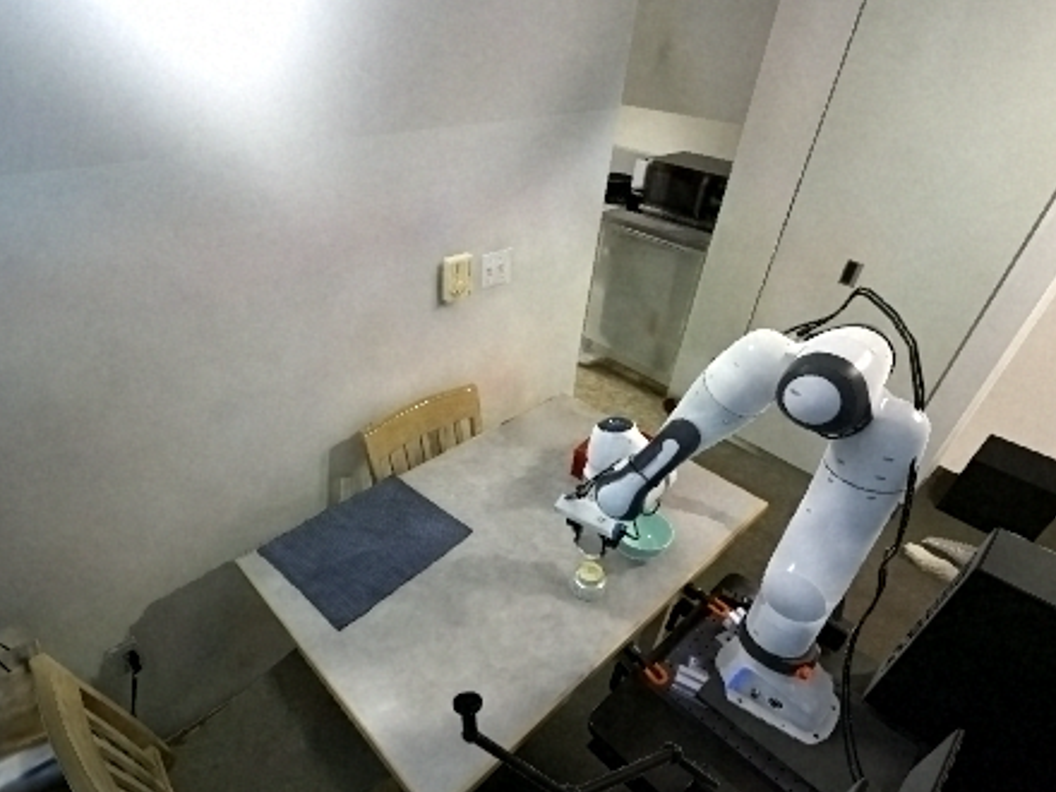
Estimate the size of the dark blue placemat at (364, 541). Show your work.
Physical span ≈ 41.2 cm
Opposite edges: (300, 590), (425, 496)
Span in pixels = sqrt((425 - 300)^2 + (590 - 496)^2) = 156 px
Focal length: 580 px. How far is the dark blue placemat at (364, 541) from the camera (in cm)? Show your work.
Depth = focal length * physical span / span in pixels = 580 * 41.2 / 156 = 153.2 cm
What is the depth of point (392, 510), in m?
1.54
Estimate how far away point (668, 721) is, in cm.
114.3
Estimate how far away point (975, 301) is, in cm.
216.5
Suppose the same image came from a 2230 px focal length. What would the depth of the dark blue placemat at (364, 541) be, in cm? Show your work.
Depth = focal length * physical span / span in pixels = 2230 * 41.2 / 156 = 588.9 cm
